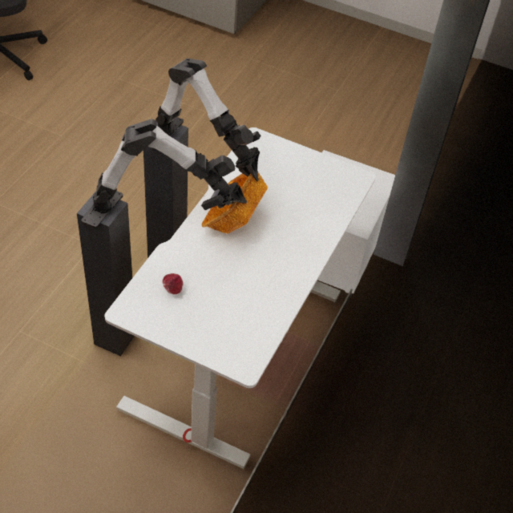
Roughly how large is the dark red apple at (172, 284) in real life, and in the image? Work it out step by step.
Actual span ≈ 7.5 cm
Edge pixels: (172, 273), (172, 294)
Apparent span = 294 - 273 = 21 px
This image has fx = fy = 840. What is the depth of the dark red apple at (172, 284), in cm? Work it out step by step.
Depth = focal length · actual span / apparent span = 840 · 7.5 / 21 = 300.0 cm
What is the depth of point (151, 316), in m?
3.019
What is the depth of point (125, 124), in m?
4.835
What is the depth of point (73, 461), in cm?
347.3
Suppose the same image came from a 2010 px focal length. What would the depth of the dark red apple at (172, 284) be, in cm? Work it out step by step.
Depth = focal length · actual span / apparent span = 2010 · 7.5 / 21 = 717.9 cm
